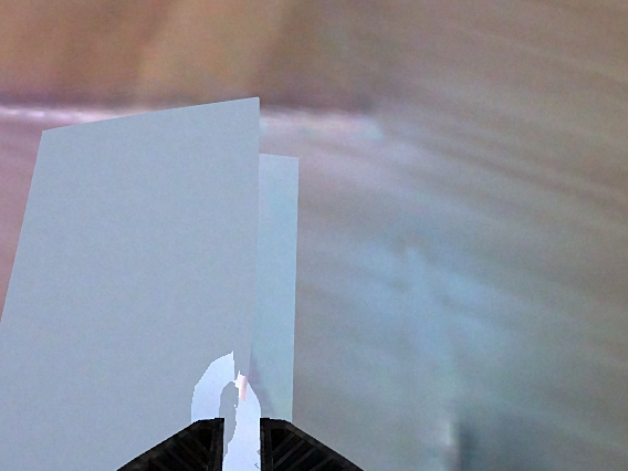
Depth of point x=95, y=377 from the viewer? About 14.0 centimeters.
Which has the larger depth value, point x=282, y=173 or point x=42, y=469? Point x=282, y=173.
Range to point x=13, y=412? About 14.3 centimeters.
What is the direct line distance between point x=42, y=469 and point x=282, y=173? About 8.7 centimeters.
